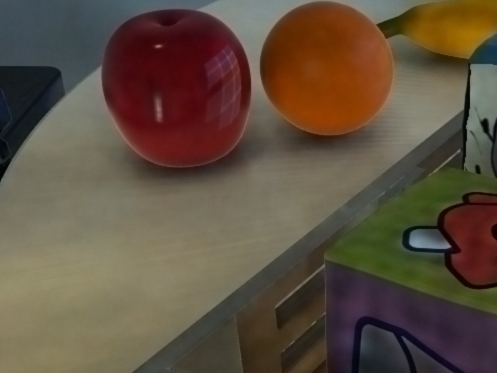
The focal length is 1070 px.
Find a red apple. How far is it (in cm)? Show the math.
Pixel: (196, 112)
Edge pixels: (176, 9), (176, 167)
Span in pixels = 167 - 9 = 158 px
Physical span ≈ 7.9 cm
Distance = focal length · physical span / span in pixels = 1070 · 7.9 / 158 = 53.5 cm
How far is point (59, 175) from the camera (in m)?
0.559
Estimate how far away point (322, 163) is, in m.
0.563
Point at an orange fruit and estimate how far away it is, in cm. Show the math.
Pixel: (320, 53)
Edge pixels: (279, 20), (374, 115)
Span in pixels = √((374 - 279)² + (115 - 20)²) = 134 px
Physical span ≈ 7.0 cm
Distance = focal length · physical span / span in pixels = 1070 · 7.0 / 134 = 55.9 cm
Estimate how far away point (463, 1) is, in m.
0.662
